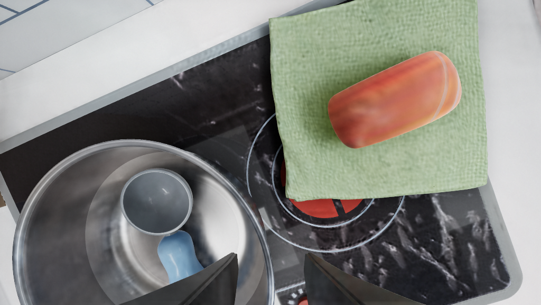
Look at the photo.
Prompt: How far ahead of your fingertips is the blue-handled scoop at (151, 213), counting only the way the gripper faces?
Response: 3.6 centimeters

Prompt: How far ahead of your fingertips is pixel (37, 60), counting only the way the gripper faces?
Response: 9.2 centimeters

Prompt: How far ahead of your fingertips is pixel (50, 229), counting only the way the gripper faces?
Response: 1.7 centimeters

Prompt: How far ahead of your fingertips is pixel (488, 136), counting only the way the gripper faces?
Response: 5.4 centimeters

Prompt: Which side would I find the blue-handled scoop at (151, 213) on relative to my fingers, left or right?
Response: left

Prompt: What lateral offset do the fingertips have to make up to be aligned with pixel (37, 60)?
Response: left by 14.5 centimeters

